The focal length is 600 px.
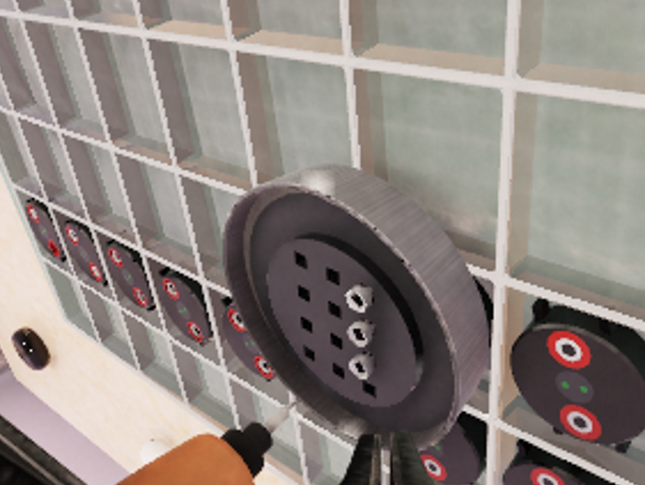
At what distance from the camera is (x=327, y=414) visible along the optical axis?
0.252 m

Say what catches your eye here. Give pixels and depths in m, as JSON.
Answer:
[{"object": "round black module", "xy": [574, 364], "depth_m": 0.178}, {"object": "round black dish", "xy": [455, 297], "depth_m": 0.181}]

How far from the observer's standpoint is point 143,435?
593mm

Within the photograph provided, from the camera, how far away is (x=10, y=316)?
2.390ft

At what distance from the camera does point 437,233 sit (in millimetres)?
186

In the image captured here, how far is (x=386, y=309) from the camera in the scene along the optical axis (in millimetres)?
195

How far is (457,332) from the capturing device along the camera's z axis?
0.179 metres

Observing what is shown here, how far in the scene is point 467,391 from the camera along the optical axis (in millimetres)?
191
